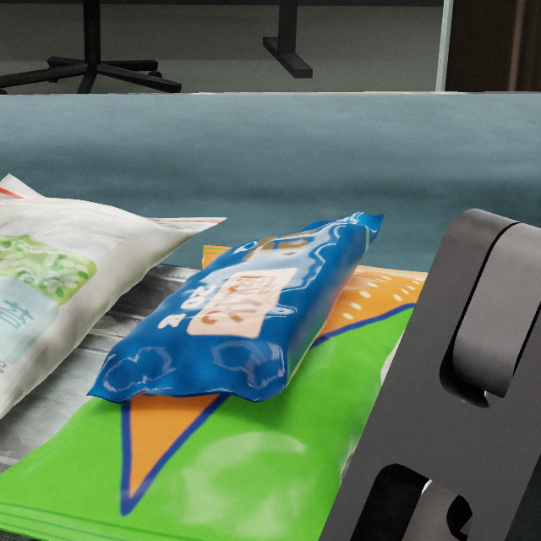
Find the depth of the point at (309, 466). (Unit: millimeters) 284 mm
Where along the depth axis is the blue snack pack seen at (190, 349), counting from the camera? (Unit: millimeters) 303 mm
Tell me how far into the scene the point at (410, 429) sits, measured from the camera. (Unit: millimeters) 142 mm
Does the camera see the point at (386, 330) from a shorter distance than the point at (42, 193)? Yes
